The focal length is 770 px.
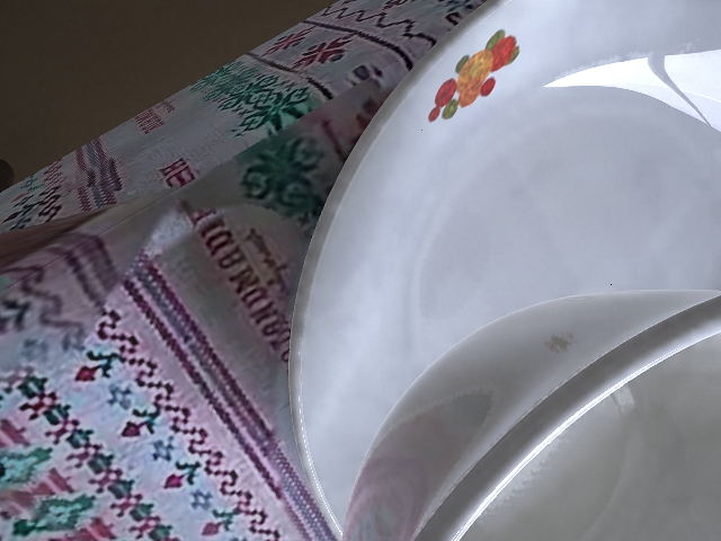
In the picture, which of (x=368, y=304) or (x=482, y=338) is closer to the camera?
(x=482, y=338)

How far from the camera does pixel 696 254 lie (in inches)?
8.72

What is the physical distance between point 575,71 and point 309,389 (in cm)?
10.0

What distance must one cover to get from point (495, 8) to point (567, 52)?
4.0cm

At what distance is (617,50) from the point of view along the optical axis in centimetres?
18.7

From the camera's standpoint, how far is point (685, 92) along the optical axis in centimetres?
20.1

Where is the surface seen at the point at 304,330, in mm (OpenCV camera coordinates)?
(-11, 12, 157)

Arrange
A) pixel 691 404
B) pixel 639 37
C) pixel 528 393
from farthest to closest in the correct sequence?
pixel 639 37
pixel 691 404
pixel 528 393

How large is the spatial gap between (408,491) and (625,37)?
13.6 centimetres

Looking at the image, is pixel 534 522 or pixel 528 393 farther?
pixel 534 522

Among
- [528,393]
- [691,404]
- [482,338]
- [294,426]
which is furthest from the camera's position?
[294,426]

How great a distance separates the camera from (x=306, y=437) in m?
0.165

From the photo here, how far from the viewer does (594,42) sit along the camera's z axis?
0.182 meters

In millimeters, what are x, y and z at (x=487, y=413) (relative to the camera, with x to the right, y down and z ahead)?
(14, 16, 88)

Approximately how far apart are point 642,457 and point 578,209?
0.073m

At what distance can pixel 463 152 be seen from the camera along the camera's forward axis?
0.187 m

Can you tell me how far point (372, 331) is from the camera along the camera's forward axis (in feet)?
0.625

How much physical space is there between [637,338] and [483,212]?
4.71 inches

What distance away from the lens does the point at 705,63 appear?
19.5 centimetres

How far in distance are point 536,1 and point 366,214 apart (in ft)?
0.183

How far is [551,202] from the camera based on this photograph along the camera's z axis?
19.9 centimetres

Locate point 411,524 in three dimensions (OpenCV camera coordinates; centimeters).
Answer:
(0.6, 2.8, 8.4)

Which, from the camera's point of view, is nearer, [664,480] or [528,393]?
[528,393]
